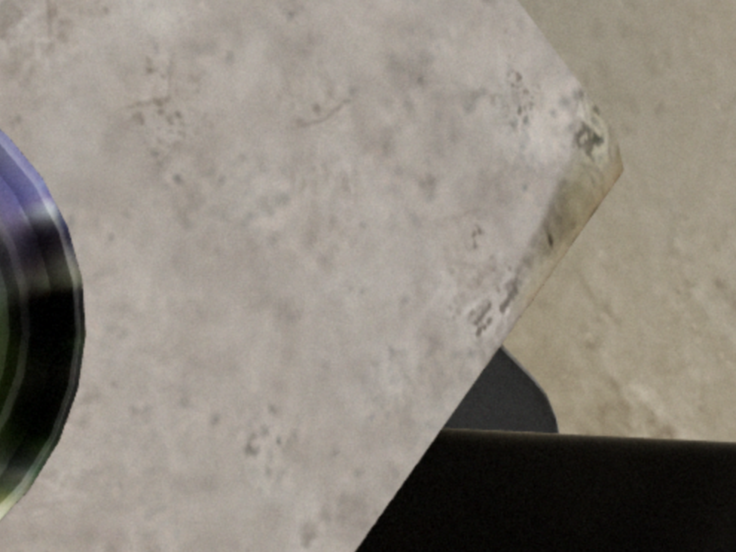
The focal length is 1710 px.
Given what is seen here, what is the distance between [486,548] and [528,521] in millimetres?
20

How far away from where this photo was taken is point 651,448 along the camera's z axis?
634 mm

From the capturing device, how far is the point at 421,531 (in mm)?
699

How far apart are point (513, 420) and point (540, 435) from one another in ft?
1.582

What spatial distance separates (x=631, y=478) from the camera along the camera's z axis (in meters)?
0.630

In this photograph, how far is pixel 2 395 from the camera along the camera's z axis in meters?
0.177

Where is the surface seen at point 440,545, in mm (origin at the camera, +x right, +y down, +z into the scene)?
(29, 107, 684)

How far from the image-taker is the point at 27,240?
0.180 metres

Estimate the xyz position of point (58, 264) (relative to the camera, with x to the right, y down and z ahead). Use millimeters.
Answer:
(-32, -1, 180)

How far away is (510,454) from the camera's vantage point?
693 millimetres

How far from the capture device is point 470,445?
717mm

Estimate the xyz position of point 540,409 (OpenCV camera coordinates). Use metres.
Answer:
(0.120, 0.093, 1.187)

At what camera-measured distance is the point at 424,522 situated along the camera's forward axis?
0.702 meters

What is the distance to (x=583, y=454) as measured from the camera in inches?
25.97
